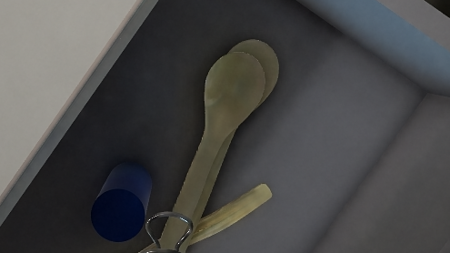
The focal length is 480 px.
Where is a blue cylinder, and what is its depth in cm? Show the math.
Pixel: (122, 202)
Opposite edges: (101, 190), (146, 213)
Span in the image = √((146 − 101)² + (213 − 190)²) = 51 px
Actual span ≈ 2.8 cm
Depth = focal length × actual span ÷ span in the image = 480 × 2.8 ÷ 51 = 26.4 cm
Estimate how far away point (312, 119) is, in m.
0.314
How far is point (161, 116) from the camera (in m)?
0.317
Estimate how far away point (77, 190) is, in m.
0.320
